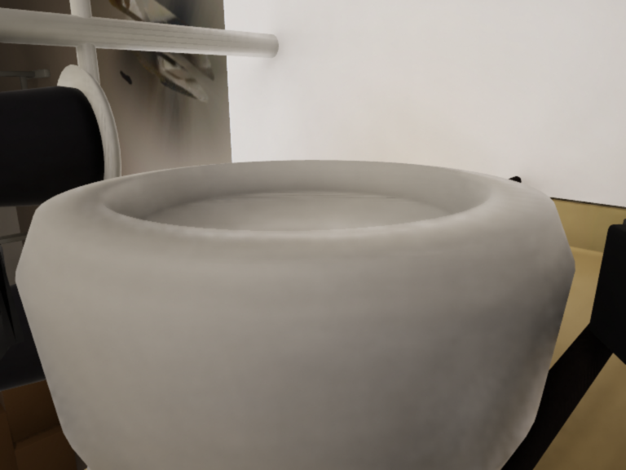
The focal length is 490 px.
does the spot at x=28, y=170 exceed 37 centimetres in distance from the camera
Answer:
nope
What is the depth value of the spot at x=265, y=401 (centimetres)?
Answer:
The spot at x=265, y=401 sits about 4.3 centimetres away.
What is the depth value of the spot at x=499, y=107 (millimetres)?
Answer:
241 millimetres from the camera.
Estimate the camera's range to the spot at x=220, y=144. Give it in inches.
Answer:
Depth: 67.2 inches.
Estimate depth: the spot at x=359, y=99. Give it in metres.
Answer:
It's roughly 0.303 metres from the lens.
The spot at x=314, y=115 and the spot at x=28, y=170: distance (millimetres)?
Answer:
Roughly 176 millimetres in a straight line.
